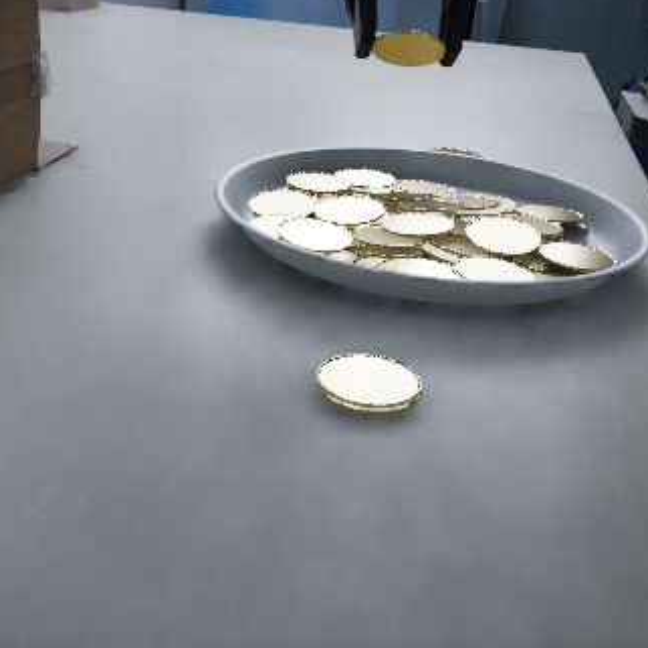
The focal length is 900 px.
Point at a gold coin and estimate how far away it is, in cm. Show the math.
Pixel: (392, 51)
Edges: (373, 48), (445, 48)
Size in pixels = 445 − 373 = 72 px
Actual size ≈ 3.2 cm
Depth = focal length × actual size ÷ size in pixels = 900 × 3.2 ÷ 72 = 40.0 cm
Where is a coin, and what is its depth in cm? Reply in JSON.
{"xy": [378, 239], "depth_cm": 39.0}
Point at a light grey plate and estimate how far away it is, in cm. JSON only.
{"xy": [459, 174], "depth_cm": 50.4}
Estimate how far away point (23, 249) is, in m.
0.375
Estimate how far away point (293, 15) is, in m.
2.223
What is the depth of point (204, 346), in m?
0.306
